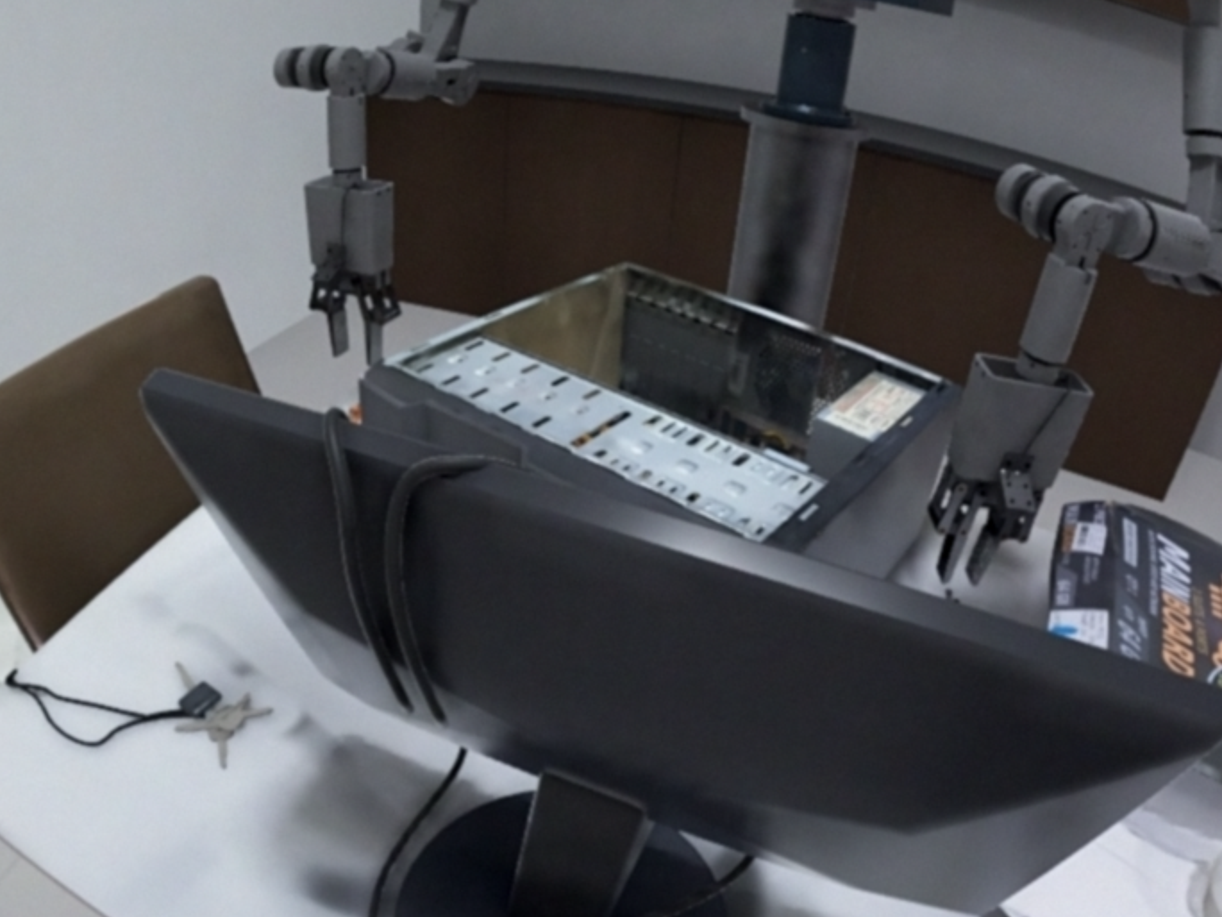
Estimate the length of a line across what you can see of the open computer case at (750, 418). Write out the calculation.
True size ≈ 48.5 cm
Edge pixels: (452, 330), (937, 474)
Size in the image = √((937 − 452)² + (474 − 330)²) = 506 px
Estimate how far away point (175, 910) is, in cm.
49.6
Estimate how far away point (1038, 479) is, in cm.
68.1
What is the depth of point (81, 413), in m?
0.814
